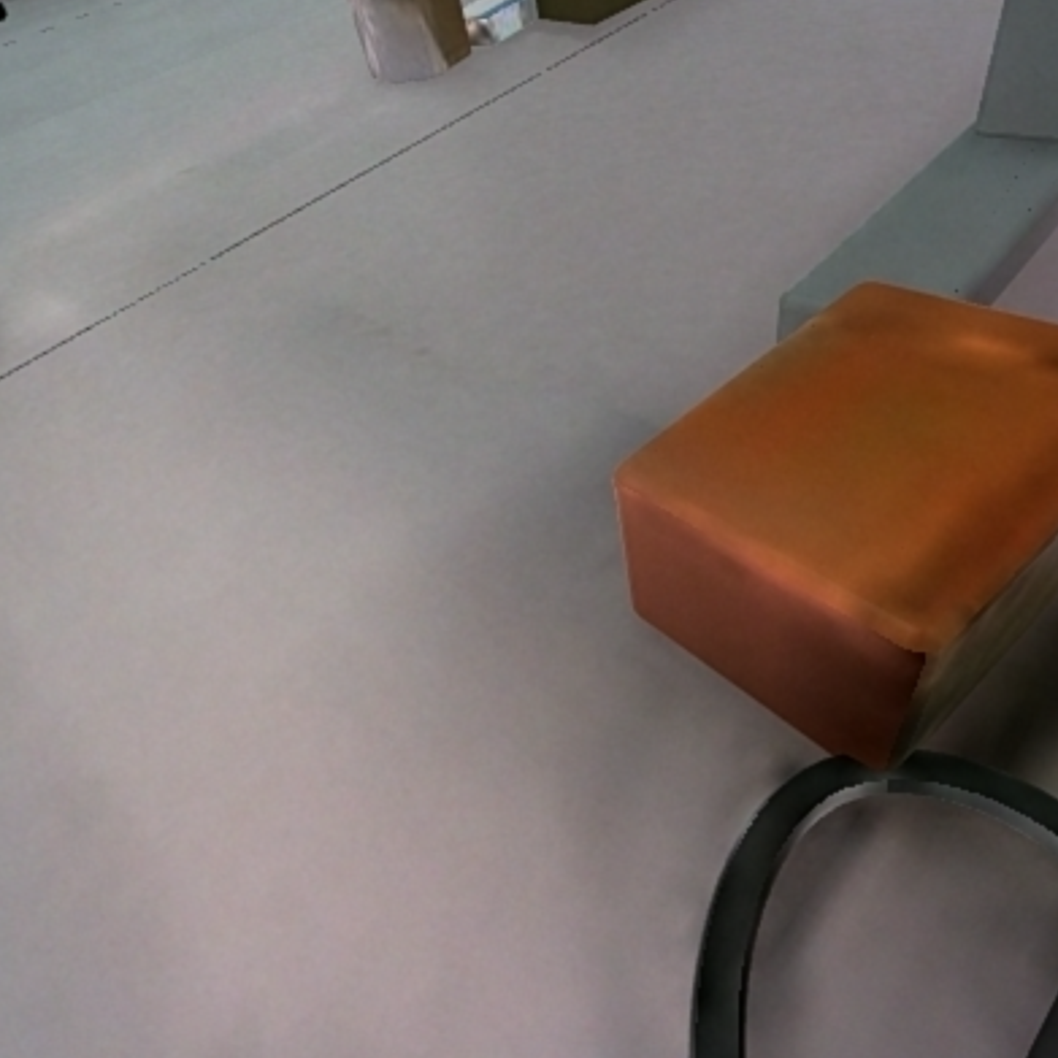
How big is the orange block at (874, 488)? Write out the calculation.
Actual size ≈ 14.1 cm
Endpoints: (712, 670), (1030, 316)
Apparent size = √((1030 - 712)² + (670 - 316)²) = 476 px
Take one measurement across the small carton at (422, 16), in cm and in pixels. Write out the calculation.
Actual size ≈ 12.0 cm
Endpoints: (357, 30), (462, 8)
Apparent size = √((462 - 357)² + (30 - 8)²) = 107 px
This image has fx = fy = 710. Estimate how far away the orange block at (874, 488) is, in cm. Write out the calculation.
Distance from the camera = focal length × actual size / apparent size = 710 × 14.1 / 476 = 21.0 cm
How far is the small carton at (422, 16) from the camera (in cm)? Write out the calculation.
Distance from the camera = focal length × actual size / apparent size = 710 × 12.0 / 107 = 79.6 cm
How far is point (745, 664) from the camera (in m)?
0.209
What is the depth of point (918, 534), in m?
0.168
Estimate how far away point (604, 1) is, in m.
0.813
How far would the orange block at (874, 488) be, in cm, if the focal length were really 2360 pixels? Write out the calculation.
Distance from the camera = focal length × actual size / apparent size = 2360 × 14.1 / 476 = 69.9 cm
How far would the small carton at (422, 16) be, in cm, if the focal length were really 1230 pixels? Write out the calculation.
Distance from the camera = focal length × actual size / apparent size = 1230 × 12.0 / 107 = 137.9 cm
